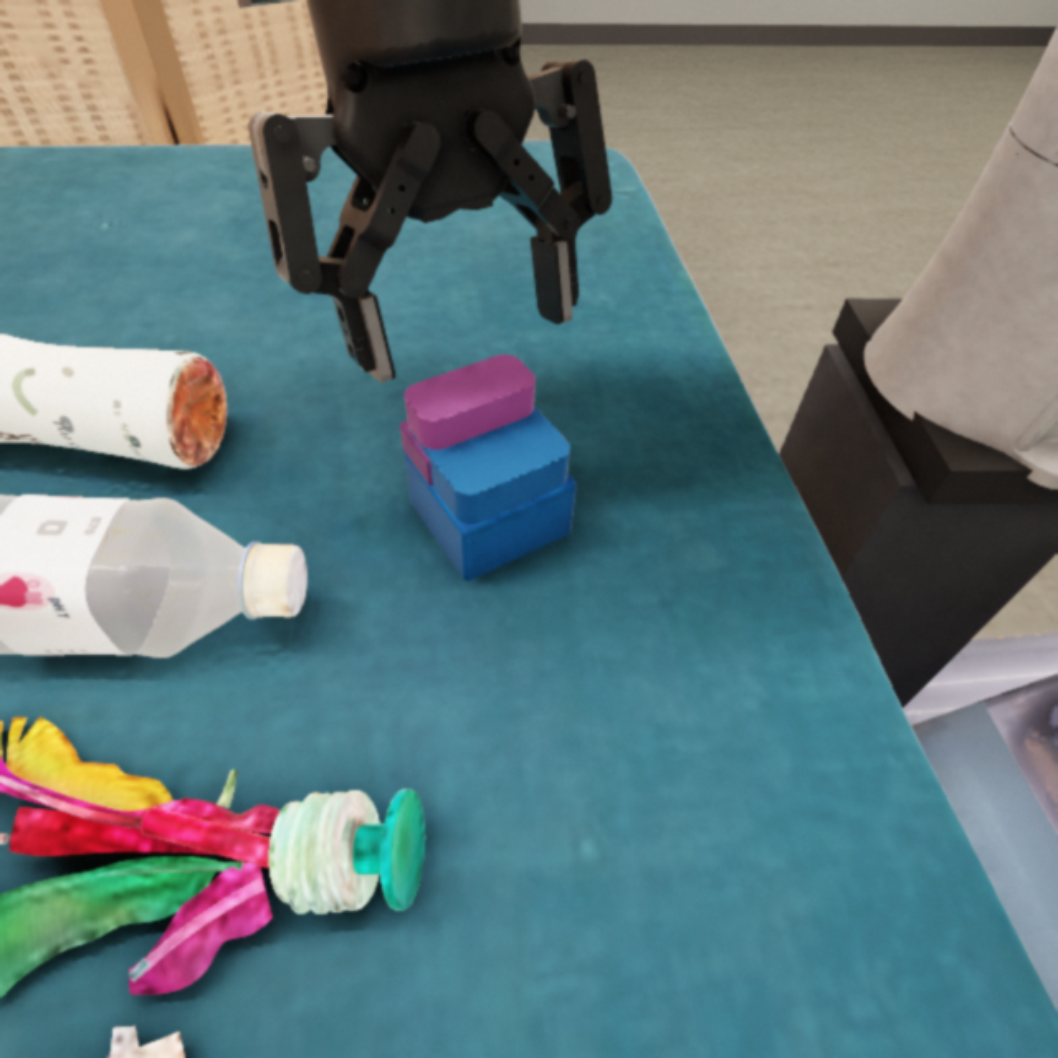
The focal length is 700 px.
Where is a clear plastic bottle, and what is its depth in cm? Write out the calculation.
Pixel: (123, 561)
Edge pixels: (127, 654), (131, 499)
Size in the image = sqrt((131 - 127)^2 + (654 - 499)^2) = 155 px
True size: about 6.7 cm
Distance from the camera = focal length * true size / size in the image = 700 * 6.7 / 155 = 30.3 cm
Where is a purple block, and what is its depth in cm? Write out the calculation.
Pixel: (462, 394)
Edge pixels: (403, 448), (522, 362)
Size in the image = sqrt((522 - 403)^2 + (448 - 362)^2) = 147 px
True size: about 7.3 cm
Distance from the camera = focal length * true size / size in the image = 700 * 7.3 / 147 = 34.8 cm
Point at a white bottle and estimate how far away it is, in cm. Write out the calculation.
Pixel: (38, 400)
Edge pixels: (106, 452), (115, 348)
Size in the image = sqrt((115 - 106)^2 + (452 - 348)^2) = 104 px
True size: about 5.5 cm
Distance from the camera = focal length * true size / size in the image = 700 * 5.5 / 104 = 37.0 cm
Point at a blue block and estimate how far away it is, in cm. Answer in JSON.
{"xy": [480, 514], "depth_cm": 32.5}
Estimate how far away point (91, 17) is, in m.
0.74
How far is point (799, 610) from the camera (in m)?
0.35
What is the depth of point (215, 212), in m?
0.59
